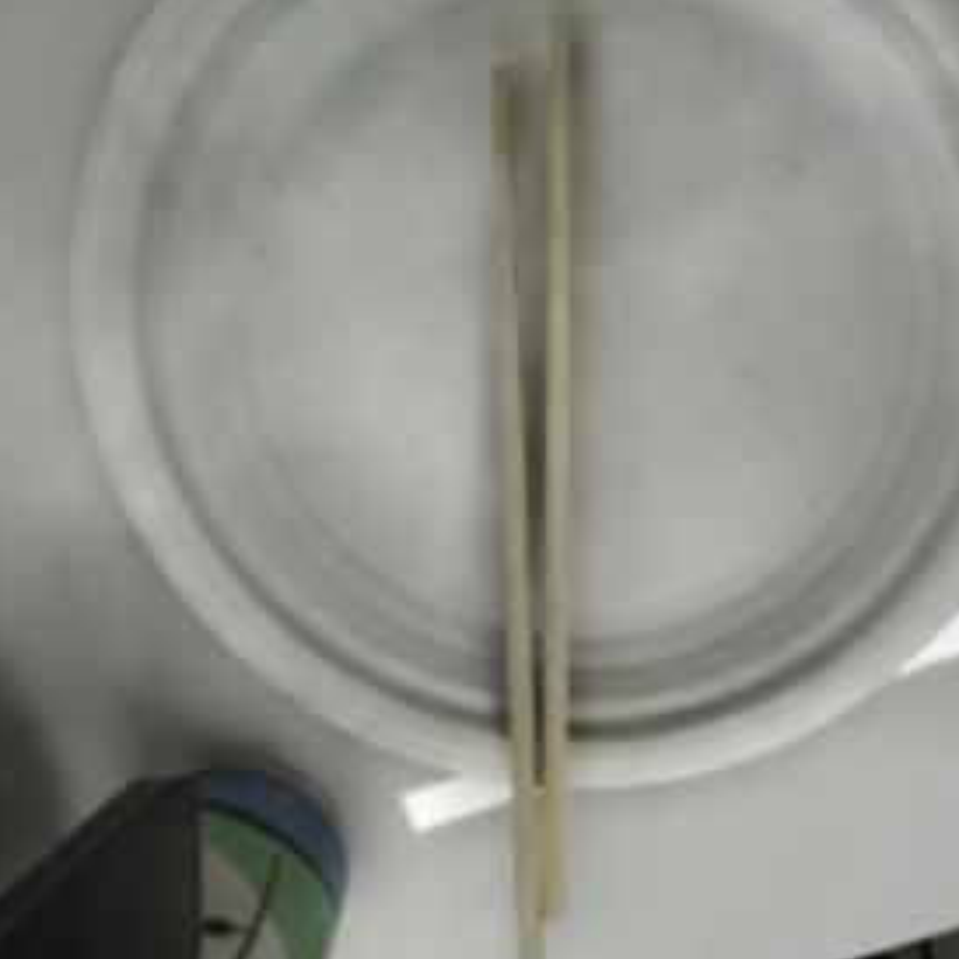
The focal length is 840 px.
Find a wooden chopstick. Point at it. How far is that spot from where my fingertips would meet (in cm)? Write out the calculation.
Where the fingertips would meet: pixel (622, 802), depth: about 9.9 cm
Wooden chopstick: pixel (554, 596), depth: about 19.9 cm
Ahead = object depth - fingertip depth = 19.9 - 9.9 = 10.0 cm
Right of the fingertips: about -1.3 cm
Down from the fingertips: about -0.2 cm
Distance = sqrt(ahead^2 + right^2 + down^2) = sqrt(10.0^2 + (-1.3)^2 + (-0.2)^2) = 10.1 cm
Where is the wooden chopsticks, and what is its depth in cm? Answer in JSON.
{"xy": [502, 78], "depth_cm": 19.7}
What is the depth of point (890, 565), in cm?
20.3
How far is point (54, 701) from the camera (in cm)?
22.9
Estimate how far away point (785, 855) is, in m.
0.235
